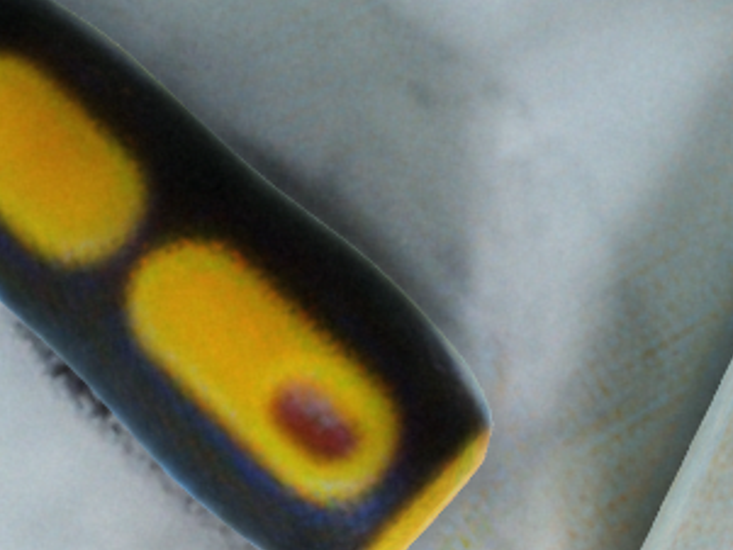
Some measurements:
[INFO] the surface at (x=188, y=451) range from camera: 12.2 cm
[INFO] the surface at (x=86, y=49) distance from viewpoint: 13.1 cm
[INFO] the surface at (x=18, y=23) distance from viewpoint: 13.0 cm
